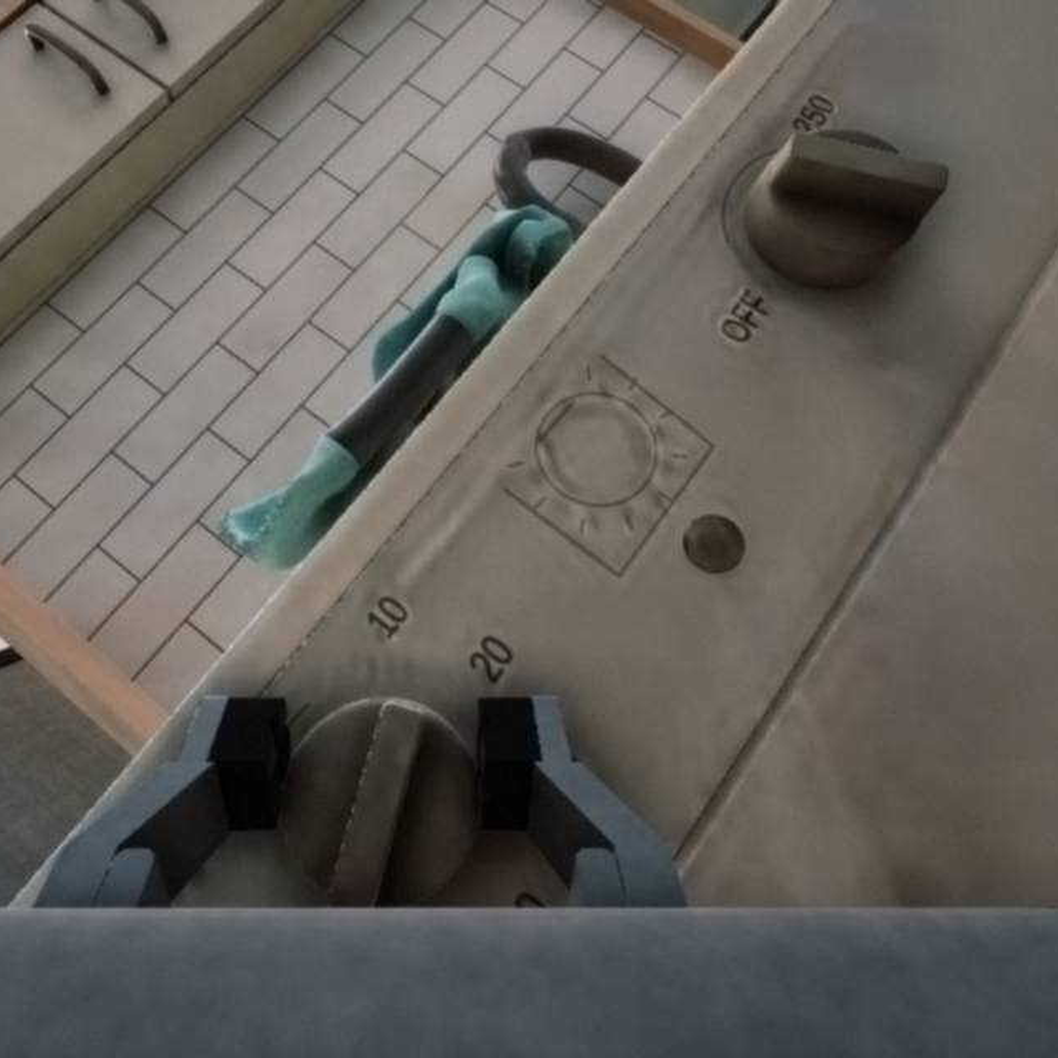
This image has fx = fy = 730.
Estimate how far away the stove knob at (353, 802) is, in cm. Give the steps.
Physical size ~ 3.6 cm
Endpoints: (281, 802), (478, 802)
Apparent size = 478 - 281 = 197 px
Depth = focal length * physical size / apparent size = 730 * 3.6 / 197 = 13.3 cm
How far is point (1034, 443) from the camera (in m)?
0.158
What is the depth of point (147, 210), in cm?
49.5
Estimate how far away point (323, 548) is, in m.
0.156
